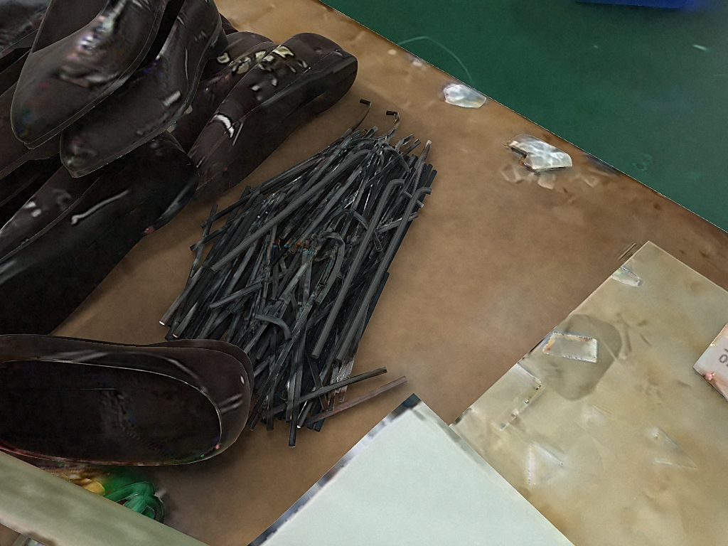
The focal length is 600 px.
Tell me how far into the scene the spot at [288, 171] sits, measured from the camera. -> 58.0 cm
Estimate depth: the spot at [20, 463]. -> 36.0 cm
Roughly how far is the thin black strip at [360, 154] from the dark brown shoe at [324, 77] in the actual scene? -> 9.2 cm
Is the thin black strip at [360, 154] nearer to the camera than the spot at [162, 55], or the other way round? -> the spot at [162, 55]
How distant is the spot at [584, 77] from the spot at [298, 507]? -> 174.1 cm
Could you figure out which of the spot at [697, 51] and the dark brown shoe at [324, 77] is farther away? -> the spot at [697, 51]
